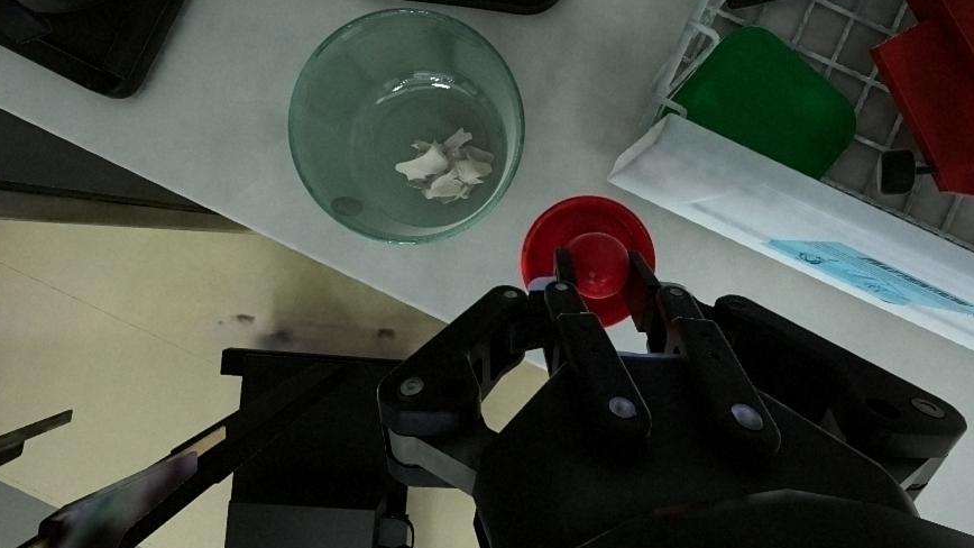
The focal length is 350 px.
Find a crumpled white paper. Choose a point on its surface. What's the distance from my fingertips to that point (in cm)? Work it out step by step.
Where the fingertips would meet: at (597, 267), depth ≈ 17.1 cm
Crumpled white paper: at (440, 179), depth ≈ 22.4 cm
Ahead = object depth - fingertip depth = 22.4 - 17.1 = 5.3 cm
Right of the fingertips ≈ -8.9 cm
Down from the fingertips ≈ -5.3 cm
Distance = √(ahead² + right² + down²) = √(5.3² + (-8.9)² + (-5.3)²) = 11.6 cm
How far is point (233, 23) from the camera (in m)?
0.283
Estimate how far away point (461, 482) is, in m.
0.075
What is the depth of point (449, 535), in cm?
112.4
